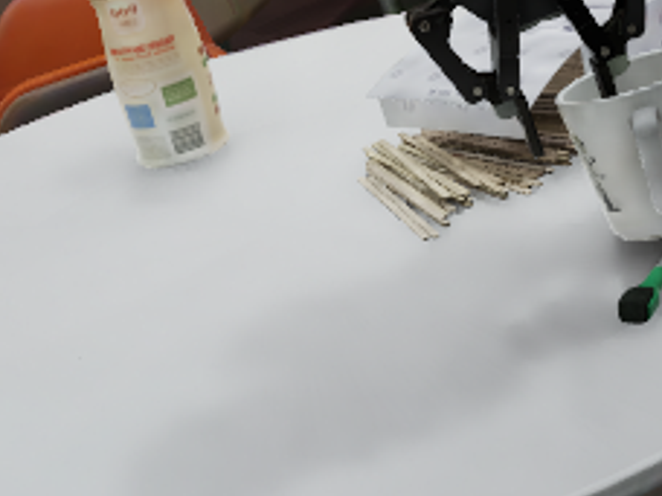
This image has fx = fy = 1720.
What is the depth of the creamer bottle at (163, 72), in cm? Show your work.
True size ≈ 7.3 cm
Opposite edges: (113, 87), (206, 60)
Apparent size = sqrt((206 - 113)^2 + (87 - 60)^2) = 97 px
Depth = focal length * true size / apparent size = 1720 * 7.3 / 97 = 129.4 cm
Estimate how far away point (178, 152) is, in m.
1.33
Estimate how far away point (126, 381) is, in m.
1.02
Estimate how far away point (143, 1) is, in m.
1.27
